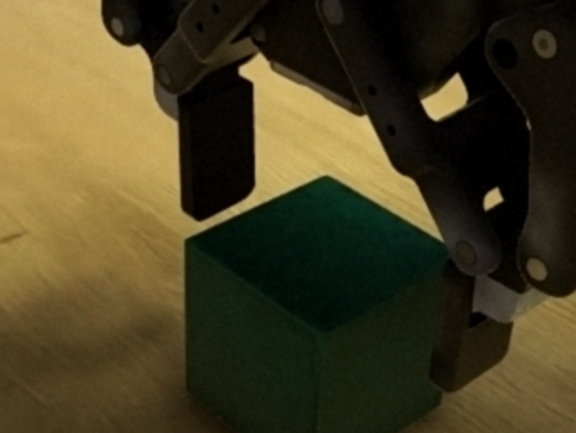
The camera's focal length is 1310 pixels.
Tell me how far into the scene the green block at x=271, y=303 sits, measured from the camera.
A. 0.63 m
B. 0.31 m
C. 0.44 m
B. 0.31 m
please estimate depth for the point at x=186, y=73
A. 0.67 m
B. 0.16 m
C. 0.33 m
C. 0.33 m
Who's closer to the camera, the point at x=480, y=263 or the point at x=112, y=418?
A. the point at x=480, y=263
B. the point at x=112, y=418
A. the point at x=480, y=263
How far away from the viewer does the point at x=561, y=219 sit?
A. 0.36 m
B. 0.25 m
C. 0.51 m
B. 0.25 m
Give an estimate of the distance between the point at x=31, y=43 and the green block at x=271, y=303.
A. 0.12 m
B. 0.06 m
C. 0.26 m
C. 0.26 m
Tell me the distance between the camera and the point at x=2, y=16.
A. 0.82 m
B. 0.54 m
B. 0.54 m
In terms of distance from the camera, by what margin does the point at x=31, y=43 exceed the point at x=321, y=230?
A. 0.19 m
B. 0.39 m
A. 0.19 m
